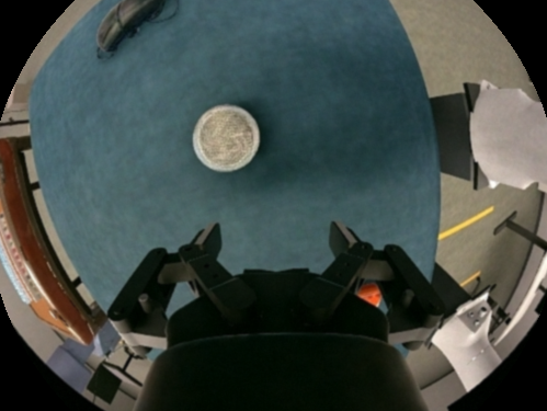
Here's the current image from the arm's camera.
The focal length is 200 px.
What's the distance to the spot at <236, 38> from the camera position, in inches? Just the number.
6.2

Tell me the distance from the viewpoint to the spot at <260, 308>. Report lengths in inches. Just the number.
2.5

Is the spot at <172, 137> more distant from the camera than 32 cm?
No.

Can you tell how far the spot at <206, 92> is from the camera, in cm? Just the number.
17.9

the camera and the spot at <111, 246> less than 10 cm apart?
No.

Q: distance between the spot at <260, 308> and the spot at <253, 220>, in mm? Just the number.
161

